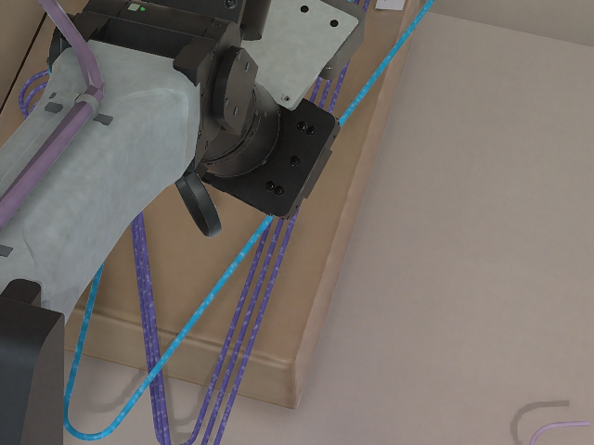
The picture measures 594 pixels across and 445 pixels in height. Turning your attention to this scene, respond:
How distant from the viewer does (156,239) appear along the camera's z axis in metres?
0.972

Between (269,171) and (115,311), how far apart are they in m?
0.183

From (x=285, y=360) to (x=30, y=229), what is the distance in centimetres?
41.9

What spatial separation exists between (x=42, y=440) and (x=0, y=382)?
0.112 feet

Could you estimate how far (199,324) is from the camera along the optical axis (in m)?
0.939

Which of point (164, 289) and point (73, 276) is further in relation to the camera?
point (164, 289)

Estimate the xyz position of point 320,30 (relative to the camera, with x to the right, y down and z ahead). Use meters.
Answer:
(0.013, -0.110, 0.833)

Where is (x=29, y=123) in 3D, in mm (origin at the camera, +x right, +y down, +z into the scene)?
(-107, -39, 583)

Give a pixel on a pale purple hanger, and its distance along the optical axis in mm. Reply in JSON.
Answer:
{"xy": [577, 423], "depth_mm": 908}

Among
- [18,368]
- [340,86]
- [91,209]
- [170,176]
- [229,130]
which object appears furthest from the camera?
[340,86]

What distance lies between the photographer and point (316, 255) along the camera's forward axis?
3.160ft

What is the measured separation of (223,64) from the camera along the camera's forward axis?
0.658m

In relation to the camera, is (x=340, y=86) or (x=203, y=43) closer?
(x=203, y=43)

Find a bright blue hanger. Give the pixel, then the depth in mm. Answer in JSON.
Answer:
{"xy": [79, 436], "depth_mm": 887}

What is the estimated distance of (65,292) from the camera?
53.8 cm

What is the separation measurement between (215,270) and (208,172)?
0.142 meters

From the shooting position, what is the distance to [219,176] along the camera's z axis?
0.826m

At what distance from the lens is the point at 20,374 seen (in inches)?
18.45

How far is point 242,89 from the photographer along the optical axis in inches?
27.16
